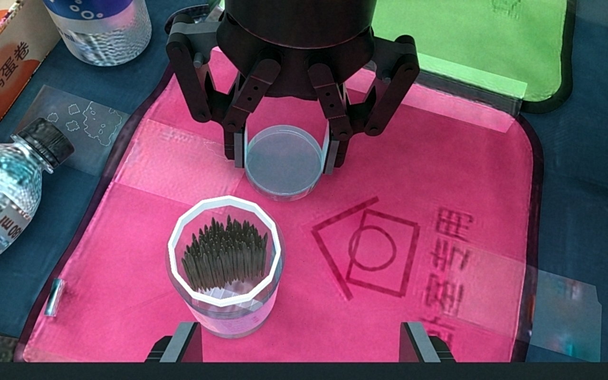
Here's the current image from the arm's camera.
farther of the surface at (117, 158) and the surface at (242, 257) ... the surface at (117, 158)
the surface at (120, 346) camera depth ... 0.302m
spatial distance the surface at (209, 87) to the surface at (65, 24) ... 0.117m
point-to-point distance the surface at (117, 158)–the surface at (22, 135) ... 0.062m
3D distance between the surface at (226, 20) and the surface at (120, 346) ... 0.198m
the surface at (226, 20) range from camera ... 0.253m
the surface at (209, 87) depth estimate ... 0.310m
